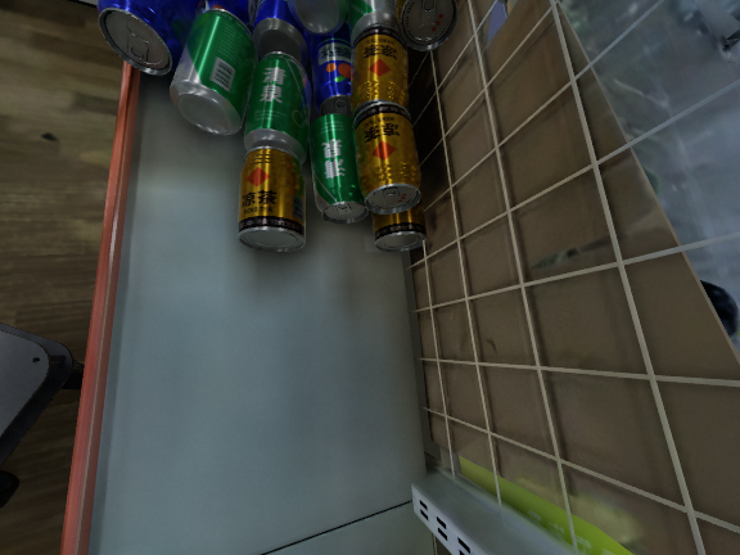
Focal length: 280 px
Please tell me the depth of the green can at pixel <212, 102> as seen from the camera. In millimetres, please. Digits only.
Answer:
281
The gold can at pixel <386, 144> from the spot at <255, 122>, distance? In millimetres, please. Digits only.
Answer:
138
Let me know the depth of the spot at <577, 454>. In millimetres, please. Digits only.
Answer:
179
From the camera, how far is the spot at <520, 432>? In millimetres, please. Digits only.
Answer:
221
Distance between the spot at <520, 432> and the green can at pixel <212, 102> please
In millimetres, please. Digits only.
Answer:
413
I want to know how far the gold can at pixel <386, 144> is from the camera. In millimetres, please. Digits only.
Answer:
263
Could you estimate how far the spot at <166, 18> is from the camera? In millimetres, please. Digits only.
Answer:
275
